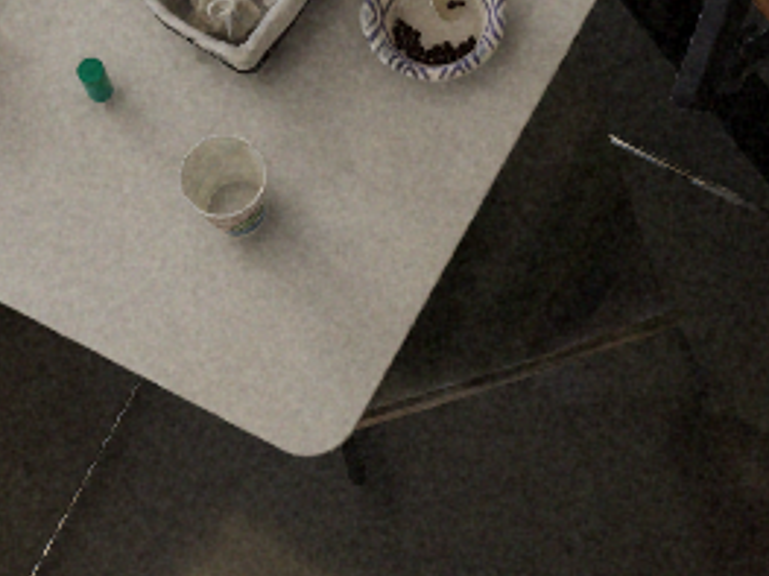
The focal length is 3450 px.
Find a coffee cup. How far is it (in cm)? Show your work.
Position in the image: (235, 200)
Opposite edges: (222, 135), (222, 233)
Size in pixels = 233 - 135 = 98 px
Physical size: about 10.2 cm
Distance = focal length * physical size / size in pixels = 3450 * 10.2 / 98 = 359.1 cm
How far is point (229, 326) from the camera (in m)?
3.514
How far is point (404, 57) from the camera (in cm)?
360.5
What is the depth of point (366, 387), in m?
3.481
